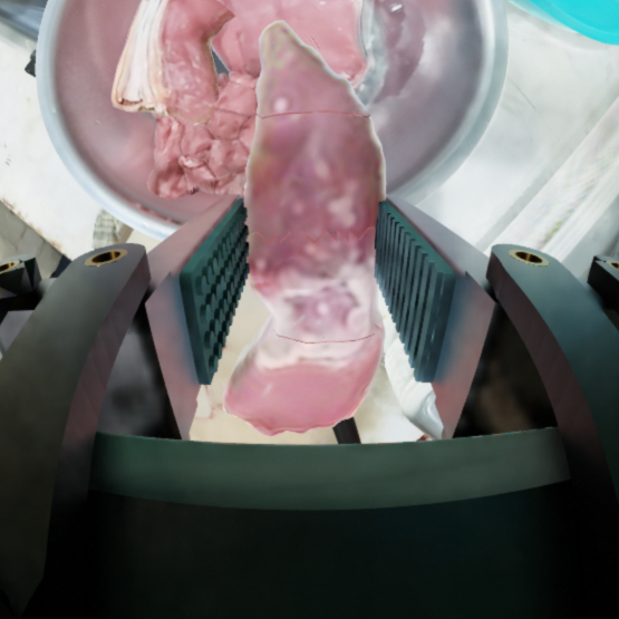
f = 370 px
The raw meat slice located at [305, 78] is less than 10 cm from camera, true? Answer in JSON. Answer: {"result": true}
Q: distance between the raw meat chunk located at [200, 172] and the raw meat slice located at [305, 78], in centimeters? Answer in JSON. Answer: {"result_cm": 18.0}
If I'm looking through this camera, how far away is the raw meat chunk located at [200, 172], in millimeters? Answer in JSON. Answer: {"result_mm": 237}
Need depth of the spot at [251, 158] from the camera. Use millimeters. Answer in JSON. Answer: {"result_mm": 92}
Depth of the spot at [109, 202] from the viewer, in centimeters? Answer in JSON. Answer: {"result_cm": 21.4}
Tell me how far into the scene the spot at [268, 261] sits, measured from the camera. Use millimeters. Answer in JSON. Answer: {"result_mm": 102}
